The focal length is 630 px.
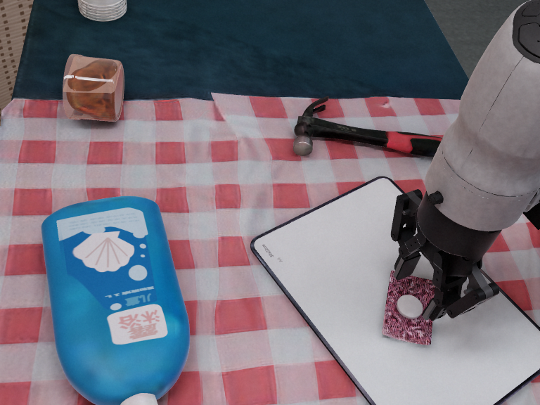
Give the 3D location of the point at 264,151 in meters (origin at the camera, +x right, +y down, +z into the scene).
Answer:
(-0.007, -0.069, 0.854)

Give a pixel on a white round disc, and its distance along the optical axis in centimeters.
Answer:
(412, 307), 70.5 centimeters

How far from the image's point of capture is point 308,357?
667mm

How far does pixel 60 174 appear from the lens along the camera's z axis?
786 mm

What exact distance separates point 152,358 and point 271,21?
0.657 metres

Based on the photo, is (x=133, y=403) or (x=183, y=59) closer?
(x=133, y=403)

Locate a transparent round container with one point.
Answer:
(86, 107)

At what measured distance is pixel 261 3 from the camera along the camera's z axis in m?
1.082

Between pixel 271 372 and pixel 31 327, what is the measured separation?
0.826ft

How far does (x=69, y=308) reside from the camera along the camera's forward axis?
0.605m

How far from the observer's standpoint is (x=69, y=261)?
63.6 centimetres

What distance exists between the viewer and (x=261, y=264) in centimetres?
73.6

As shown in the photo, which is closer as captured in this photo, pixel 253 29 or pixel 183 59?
pixel 183 59

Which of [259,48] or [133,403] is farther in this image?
[259,48]

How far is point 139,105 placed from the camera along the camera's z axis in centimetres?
88.3

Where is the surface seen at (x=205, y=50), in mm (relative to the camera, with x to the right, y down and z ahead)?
(-100, -236, 979)

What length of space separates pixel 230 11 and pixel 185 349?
643mm

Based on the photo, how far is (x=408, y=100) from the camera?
961 millimetres

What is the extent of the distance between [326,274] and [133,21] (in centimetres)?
54.3

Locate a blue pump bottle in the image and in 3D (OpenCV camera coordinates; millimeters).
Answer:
(114, 349), at (-143, 136, 581)
